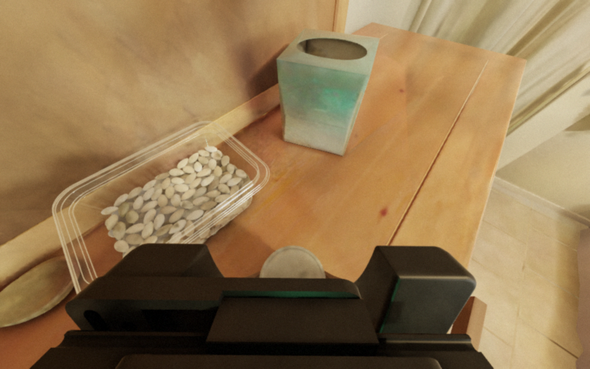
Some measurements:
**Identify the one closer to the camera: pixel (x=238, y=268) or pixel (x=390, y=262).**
pixel (x=390, y=262)

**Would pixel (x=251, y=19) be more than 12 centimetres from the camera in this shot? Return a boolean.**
true

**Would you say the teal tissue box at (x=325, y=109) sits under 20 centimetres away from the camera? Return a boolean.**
false

